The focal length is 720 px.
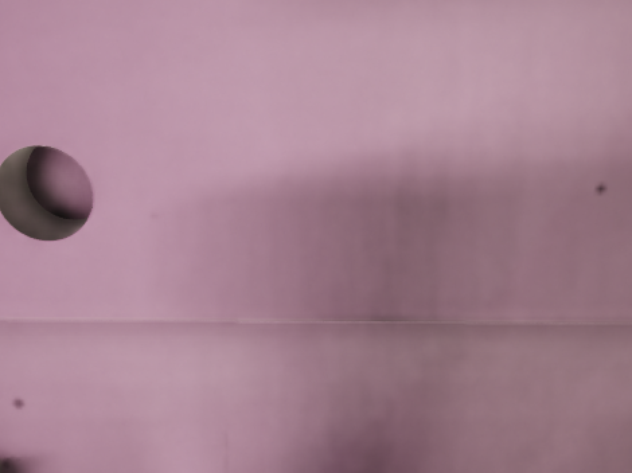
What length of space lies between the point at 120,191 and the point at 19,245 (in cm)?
2.1

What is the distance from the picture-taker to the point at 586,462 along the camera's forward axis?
6.13 inches

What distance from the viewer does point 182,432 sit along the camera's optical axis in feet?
0.51

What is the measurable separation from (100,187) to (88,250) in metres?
0.01

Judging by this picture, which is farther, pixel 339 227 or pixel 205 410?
pixel 205 410

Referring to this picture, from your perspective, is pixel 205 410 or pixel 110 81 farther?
pixel 205 410

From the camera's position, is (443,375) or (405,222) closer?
(405,222)

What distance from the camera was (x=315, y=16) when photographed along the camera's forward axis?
11.6cm

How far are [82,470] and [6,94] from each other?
0.273 ft

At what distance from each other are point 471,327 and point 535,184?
0.04 m

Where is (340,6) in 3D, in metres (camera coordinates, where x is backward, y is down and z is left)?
(-0.116, -0.037, -0.004)

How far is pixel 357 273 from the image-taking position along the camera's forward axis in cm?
12.9

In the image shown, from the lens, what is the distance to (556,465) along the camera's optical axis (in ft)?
0.51

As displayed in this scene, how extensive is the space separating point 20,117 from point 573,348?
0.375 ft

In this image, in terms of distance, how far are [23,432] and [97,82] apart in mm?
80

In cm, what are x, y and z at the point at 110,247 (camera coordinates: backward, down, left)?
(-12.8, 0.2, 3.6)

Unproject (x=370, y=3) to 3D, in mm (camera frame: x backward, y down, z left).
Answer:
(-116, -37, -9)

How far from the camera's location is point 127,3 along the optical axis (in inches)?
4.57

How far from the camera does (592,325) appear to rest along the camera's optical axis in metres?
0.15

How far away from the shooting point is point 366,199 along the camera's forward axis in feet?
0.41

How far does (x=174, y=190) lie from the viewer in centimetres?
12.5
